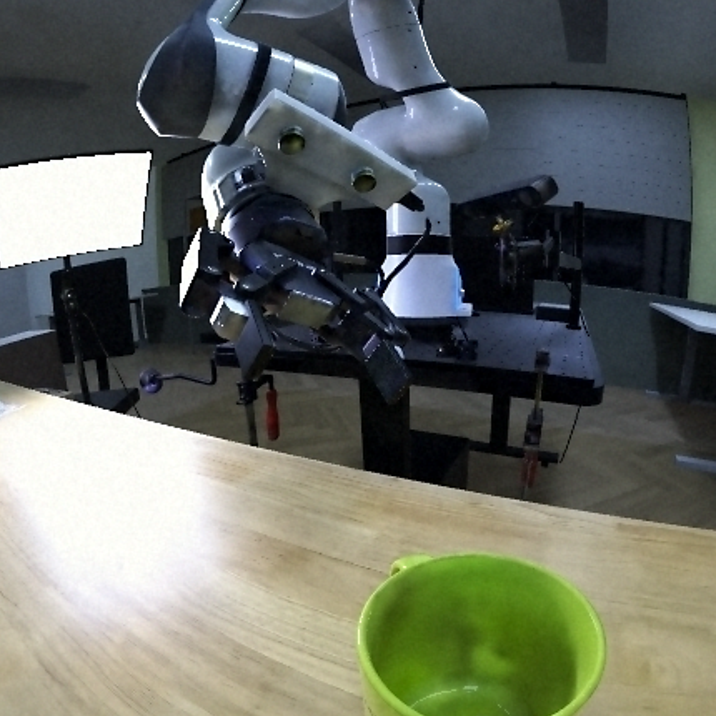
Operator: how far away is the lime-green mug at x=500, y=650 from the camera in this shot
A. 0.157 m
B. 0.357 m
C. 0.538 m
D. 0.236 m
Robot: A.
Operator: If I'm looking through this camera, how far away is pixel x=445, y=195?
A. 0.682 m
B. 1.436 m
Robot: A.
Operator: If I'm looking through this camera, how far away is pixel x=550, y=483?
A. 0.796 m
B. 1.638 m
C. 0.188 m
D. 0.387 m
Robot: B.
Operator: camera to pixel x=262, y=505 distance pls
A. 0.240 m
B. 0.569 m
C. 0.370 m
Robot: C.
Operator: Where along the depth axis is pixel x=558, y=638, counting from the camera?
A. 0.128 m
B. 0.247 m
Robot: A.
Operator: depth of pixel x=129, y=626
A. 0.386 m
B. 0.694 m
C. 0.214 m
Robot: C.
